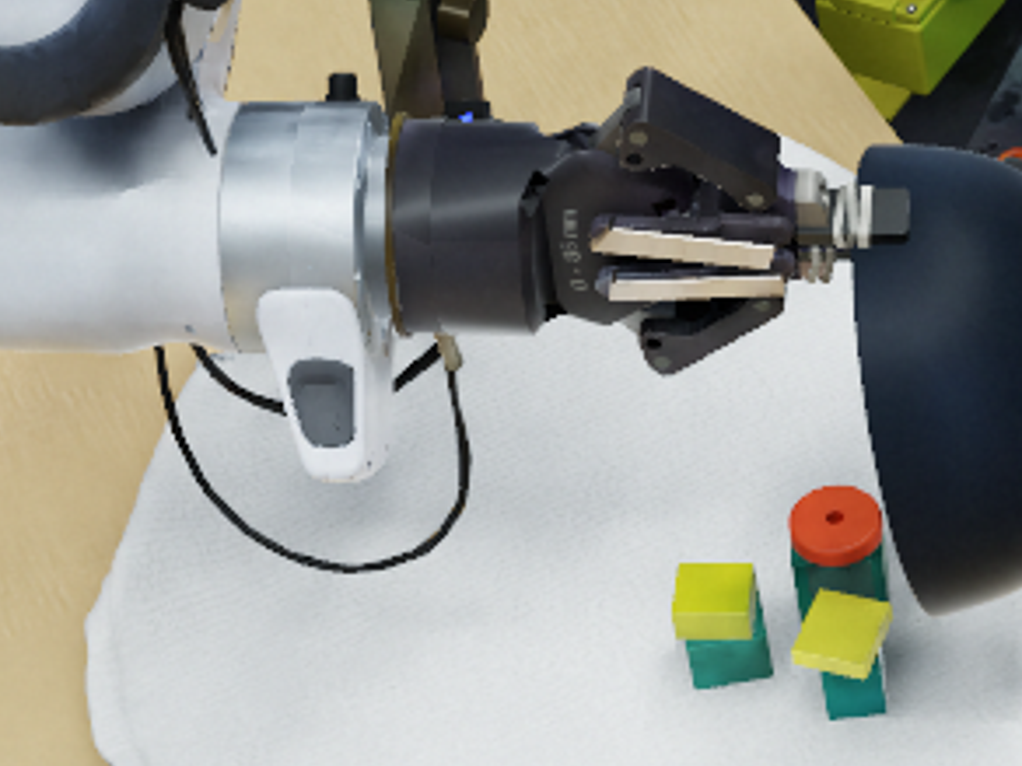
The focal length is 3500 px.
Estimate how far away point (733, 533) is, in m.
1.413
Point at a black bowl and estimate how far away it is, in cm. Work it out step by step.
Pixel: (978, 438)
Opposite edges: (955, 147), (1011, 594)
Size in the image = √((1011 - 955)² + (594 - 147)²) = 450 px
True size ≈ 15.8 cm
Depth = focal length · true size / size in the image = 3500 · 15.8 / 450 = 122.9 cm
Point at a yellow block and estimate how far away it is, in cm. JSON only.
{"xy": [831, 617], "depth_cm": 131.4}
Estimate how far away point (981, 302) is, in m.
1.180
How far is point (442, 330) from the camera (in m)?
1.201
